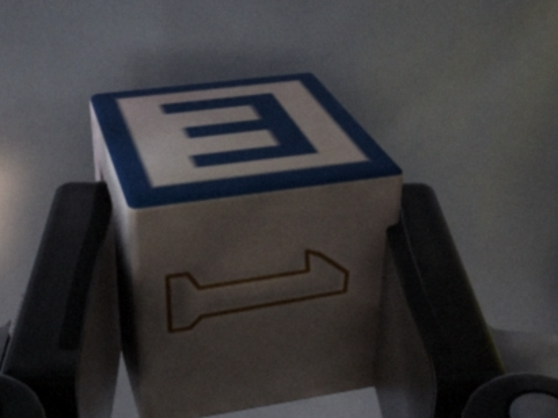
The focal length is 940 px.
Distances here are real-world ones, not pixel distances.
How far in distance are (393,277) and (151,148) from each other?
0.098 feet

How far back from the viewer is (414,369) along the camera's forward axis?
91mm

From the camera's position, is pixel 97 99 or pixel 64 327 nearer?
pixel 64 327

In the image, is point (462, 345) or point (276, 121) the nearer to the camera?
point (462, 345)

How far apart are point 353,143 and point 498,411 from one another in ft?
0.13

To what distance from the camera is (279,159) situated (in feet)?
0.34

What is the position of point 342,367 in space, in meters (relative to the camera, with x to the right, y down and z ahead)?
(0.007, 0.019, 0.112)

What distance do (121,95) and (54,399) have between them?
0.05 m

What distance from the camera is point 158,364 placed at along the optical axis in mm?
103

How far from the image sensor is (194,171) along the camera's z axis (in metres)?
0.10

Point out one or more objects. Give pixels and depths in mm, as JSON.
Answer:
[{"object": "wooden block", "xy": [202, 212], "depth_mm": 96}]

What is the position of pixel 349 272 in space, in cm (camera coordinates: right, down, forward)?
(0.8, 0.7, 10.5)

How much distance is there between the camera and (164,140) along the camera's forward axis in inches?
4.16

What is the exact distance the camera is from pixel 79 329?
0.09 metres

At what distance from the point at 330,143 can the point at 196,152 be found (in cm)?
1.5

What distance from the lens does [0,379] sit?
0.08m

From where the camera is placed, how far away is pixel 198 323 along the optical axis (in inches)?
4.03
